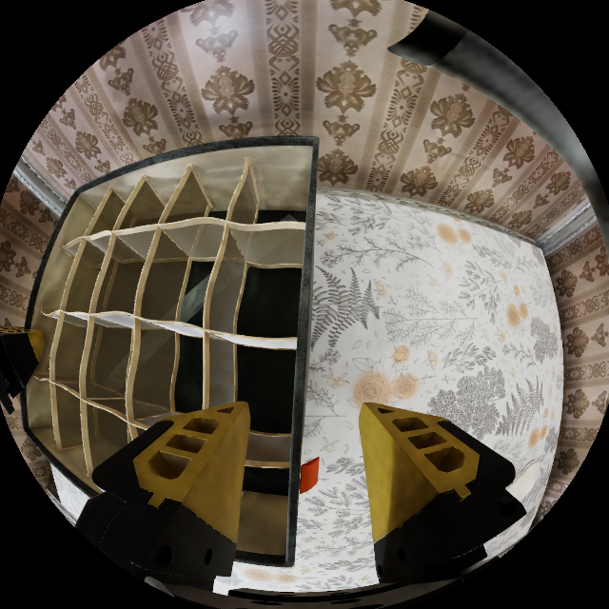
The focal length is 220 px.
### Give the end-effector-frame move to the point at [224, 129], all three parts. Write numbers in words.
one hundred ten millimetres left, two hundred twenty-eight millimetres up, two hundred twenty-five millimetres forward

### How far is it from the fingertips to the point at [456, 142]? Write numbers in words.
three hundred sixty-five millimetres

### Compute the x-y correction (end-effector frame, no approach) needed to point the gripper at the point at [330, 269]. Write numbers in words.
thirty-two millimetres right, twenty-six millimetres up

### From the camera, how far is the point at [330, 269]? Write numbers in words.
two hundred sixty-six millimetres

